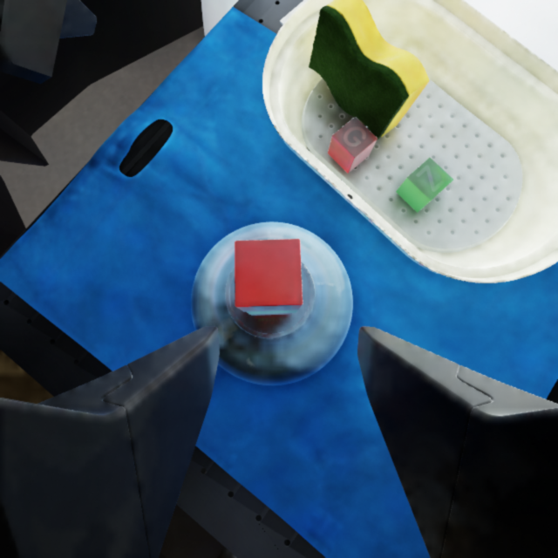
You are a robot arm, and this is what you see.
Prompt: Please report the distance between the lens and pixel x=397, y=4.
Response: Estimated at 31.3 centimeters.

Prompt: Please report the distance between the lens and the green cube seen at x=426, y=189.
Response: Estimated at 28.3 centimeters.

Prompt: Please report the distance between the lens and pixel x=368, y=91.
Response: Estimated at 28.3 centimeters.

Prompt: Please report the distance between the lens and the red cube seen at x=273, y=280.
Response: Estimated at 14.1 centimeters.

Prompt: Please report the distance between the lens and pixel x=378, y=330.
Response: Estimated at 9.4 centimeters.

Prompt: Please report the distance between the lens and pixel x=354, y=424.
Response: Estimated at 28.3 centimeters.

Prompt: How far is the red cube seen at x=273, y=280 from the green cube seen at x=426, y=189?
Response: Somewhere around 20.9 centimeters.

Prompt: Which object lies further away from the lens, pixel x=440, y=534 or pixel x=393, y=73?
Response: Pixel x=393, y=73 is the farther one.

